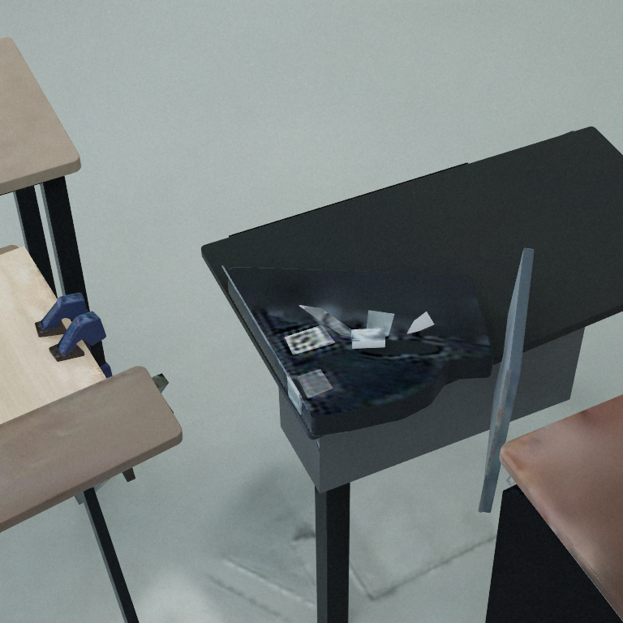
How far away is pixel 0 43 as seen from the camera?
2.234 metres

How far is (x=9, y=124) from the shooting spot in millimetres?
2072

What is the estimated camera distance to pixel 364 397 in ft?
5.598

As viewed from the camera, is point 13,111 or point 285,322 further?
point 13,111

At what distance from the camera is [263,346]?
1812mm

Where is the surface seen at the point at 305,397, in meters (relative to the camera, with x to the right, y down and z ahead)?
(-0.008, 0.111, 1.708)

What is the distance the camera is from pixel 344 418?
5.571 ft

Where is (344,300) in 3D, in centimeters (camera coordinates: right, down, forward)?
(4.6, -1.5, 183.3)

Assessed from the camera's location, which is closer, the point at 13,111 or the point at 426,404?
the point at 426,404

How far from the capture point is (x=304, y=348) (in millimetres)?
1769

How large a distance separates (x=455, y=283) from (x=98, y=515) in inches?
23.13

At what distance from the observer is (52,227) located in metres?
2.125

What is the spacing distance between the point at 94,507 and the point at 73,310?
0.870 ft

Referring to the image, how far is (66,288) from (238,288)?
48.3cm

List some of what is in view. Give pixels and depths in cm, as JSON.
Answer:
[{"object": "clamp", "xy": [62, 350], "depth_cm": 168.9}, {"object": "black case", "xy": [331, 341], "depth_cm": 177.7}]

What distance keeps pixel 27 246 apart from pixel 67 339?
2.819 ft

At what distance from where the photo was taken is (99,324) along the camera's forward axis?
1.699 m

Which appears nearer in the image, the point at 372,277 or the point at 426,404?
the point at 426,404
